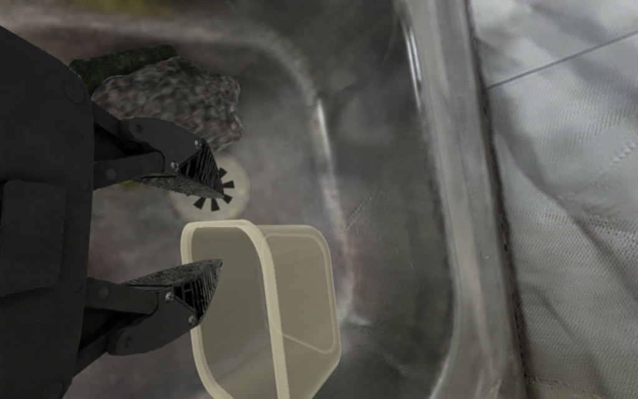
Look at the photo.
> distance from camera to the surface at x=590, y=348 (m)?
0.242
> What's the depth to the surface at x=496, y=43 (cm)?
25.7
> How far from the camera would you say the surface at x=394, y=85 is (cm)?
25.8
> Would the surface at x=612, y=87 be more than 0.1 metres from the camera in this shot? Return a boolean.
True
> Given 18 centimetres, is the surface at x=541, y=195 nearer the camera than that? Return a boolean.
False
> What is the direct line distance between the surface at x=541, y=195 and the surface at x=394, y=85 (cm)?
17.0
